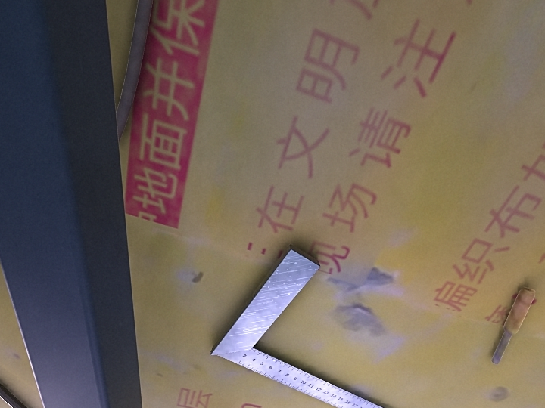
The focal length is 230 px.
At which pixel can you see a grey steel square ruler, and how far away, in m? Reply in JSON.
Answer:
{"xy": [280, 292], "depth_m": 0.184}

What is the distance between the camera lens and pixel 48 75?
0.072m

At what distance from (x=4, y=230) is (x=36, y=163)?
28 millimetres

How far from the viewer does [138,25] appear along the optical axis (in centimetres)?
14.9

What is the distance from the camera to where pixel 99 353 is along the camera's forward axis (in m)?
0.093

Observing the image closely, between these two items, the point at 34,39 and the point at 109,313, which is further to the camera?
the point at 109,313

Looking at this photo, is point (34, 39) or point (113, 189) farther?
point (113, 189)

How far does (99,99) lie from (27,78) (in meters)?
0.020

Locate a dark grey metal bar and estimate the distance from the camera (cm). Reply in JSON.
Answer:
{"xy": [14, 49], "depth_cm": 7.0}

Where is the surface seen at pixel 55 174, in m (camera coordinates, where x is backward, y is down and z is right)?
(-0.076, -0.007, -0.067)

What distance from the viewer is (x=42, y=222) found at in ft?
0.261

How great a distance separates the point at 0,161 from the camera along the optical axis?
0.076 meters

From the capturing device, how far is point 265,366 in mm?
210

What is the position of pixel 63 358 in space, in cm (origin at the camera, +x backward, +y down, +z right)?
(-9.1, 6.8, -8.7)

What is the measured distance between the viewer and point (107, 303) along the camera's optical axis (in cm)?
9.7

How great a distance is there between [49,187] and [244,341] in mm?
185

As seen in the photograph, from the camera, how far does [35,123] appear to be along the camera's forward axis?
73mm
